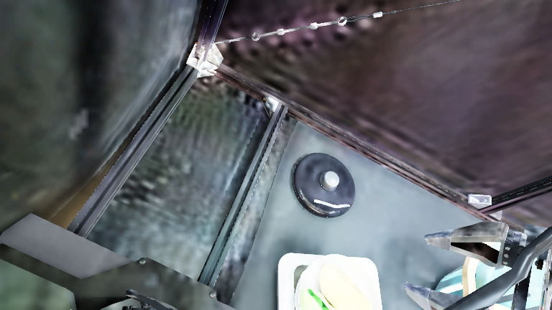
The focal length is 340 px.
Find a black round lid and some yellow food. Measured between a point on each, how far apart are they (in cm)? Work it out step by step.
Black round lid: at (327, 184), depth: about 53.7 cm
Yellow food: at (343, 291), depth: about 42.3 cm
Gap across the image: about 12.3 cm
Depth gap = 53.7 - 42.3 = 11.4 cm
Total distance = sqrt(gap across the image^2 + depth gap^2) = sqrt(12.3^2 + 11.4^2) = 16.8 cm
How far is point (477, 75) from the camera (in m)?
0.454
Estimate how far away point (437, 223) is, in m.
0.620
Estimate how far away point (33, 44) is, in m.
0.225
